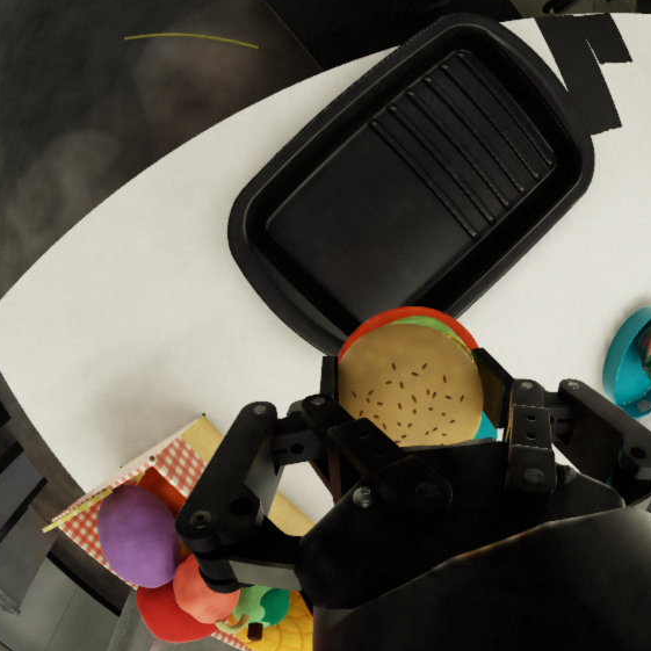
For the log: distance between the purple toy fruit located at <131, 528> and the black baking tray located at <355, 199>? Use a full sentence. distance from the purple toy fruit located at <131, 528> to the black baking tray located at <355, 199> is roughly 266 mm
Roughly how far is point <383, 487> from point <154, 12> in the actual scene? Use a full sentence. The real-world distance between point <383, 487> and point <154, 12> is approximately 1329 mm.
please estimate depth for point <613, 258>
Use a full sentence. From the lens, point <613, 258> is about 231 mm away.
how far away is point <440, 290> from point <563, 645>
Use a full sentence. In the real scene, point <563, 645> and point <440, 290> are separated by 231 mm, point to point.
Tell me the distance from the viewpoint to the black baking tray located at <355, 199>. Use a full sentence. In camera coordinates, the black baking tray located at <355, 199> has a depth of 226 mm.
